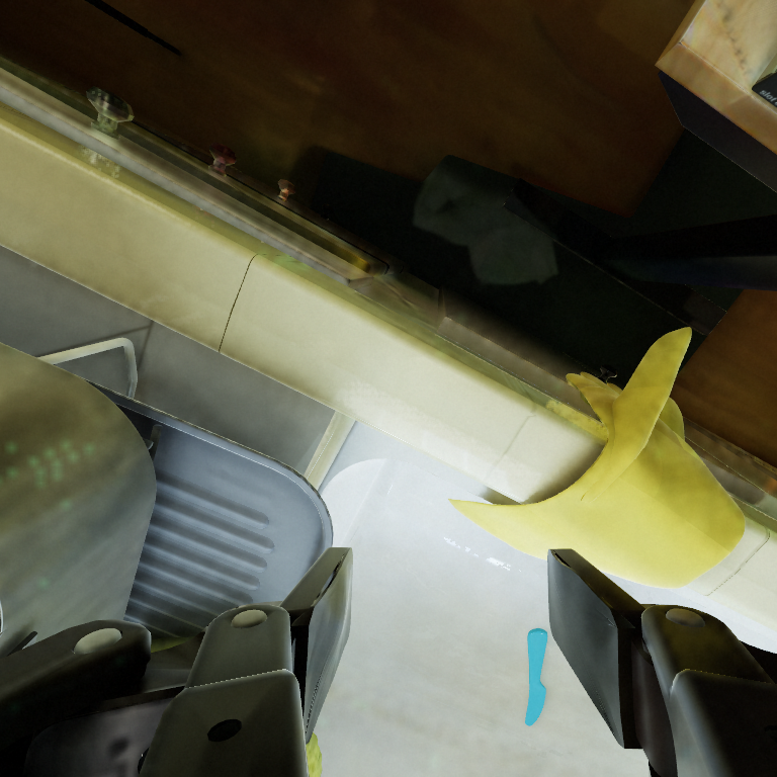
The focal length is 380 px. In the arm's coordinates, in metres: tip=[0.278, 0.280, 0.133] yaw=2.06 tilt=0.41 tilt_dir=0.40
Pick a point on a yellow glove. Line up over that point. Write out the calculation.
Yellow glove: pixel (641, 532)
Where the gripper would land: (444, 430)
Error right in the picture ≈ 0.103 m
Error up in the picture ≈ -0.049 m
Picture right, in the arm's axes = (cos(yaw), sin(yaw)) = (cos(2.06), sin(2.06)) = (-0.470, 0.883)
Picture up, in the arm's axes = (-sin(yaw), cos(yaw)) = (-0.883, -0.470)
Move = error right × picture right + error up × picture up = 0.103 × (-0.470, 0.883) + (-0.049) × (-0.883, -0.470) = (-0.005, 0.114) m
Target = tip + move = (0.278, 0.280) + (-0.005, 0.114) = (0.273, 0.394) m
Distance to move = √((-0.005)² + 0.114²) = 0.114 m
Lined up before the move (within 0.02 m)? 0.114 ≥ 0.02, so no
